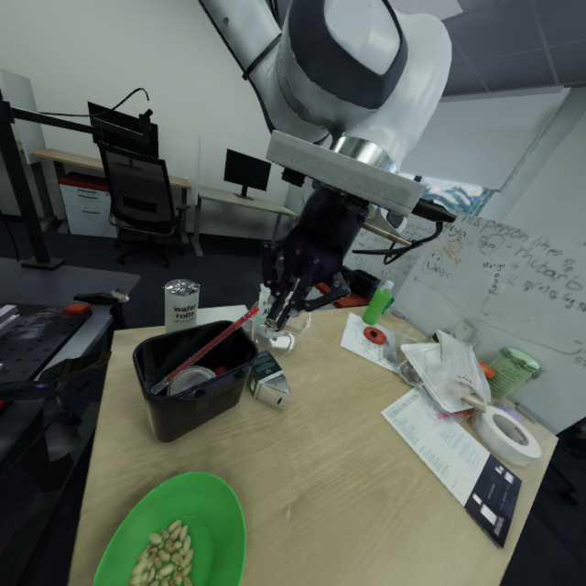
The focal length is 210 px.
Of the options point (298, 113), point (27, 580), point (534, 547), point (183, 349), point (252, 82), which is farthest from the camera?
point (534, 547)

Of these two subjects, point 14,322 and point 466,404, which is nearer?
point 14,322

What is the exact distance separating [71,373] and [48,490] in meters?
0.75

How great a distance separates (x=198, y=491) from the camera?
31.8 centimetres

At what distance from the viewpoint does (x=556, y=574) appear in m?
0.98

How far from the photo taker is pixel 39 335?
0.44 meters

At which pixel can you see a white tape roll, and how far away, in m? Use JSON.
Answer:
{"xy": [491, 425], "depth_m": 0.576}

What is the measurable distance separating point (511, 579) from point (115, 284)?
1994 millimetres

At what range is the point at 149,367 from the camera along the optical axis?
1.275 feet

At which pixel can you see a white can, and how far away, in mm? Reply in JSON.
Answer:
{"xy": [179, 294], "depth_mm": 445}

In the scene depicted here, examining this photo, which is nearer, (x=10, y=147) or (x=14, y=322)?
(x=14, y=322)

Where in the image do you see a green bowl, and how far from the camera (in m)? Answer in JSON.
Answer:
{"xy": [216, 550], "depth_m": 0.292}

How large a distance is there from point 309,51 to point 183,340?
43.9 centimetres

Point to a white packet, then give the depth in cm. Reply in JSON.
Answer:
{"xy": [466, 365], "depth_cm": 68.9}

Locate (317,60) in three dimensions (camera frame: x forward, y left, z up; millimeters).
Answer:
(178, -20, 195)

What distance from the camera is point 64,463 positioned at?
2.403 feet

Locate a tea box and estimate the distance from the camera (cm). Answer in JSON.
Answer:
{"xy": [265, 375], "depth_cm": 49.2}

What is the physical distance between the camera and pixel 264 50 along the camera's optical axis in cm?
25.6

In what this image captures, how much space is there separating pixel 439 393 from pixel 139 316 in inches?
73.31

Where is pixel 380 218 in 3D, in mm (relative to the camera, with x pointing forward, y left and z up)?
(254, -105, 90)

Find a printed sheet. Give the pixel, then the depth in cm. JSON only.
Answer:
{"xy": [493, 515], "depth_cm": 43.1}

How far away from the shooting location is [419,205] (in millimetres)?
159

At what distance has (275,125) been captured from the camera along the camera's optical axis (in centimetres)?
28.8
